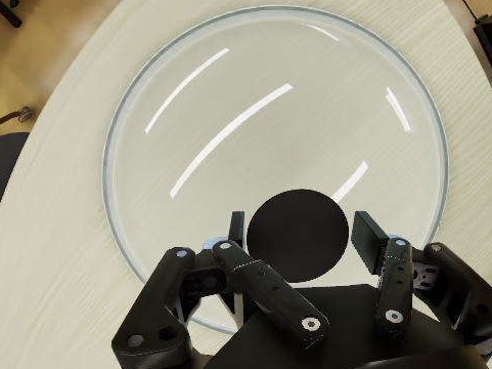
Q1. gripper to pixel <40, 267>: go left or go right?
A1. Left

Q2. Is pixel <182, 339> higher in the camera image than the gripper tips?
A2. No

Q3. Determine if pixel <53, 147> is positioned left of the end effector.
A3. Yes

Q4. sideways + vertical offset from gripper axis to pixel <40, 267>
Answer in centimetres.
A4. Left 25.0cm, down 7.2cm

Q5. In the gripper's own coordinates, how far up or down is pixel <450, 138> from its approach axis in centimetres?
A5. Up 5.5cm

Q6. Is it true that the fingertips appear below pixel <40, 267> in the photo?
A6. No

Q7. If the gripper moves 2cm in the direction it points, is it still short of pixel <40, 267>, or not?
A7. Yes

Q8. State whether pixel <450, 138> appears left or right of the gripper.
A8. Right

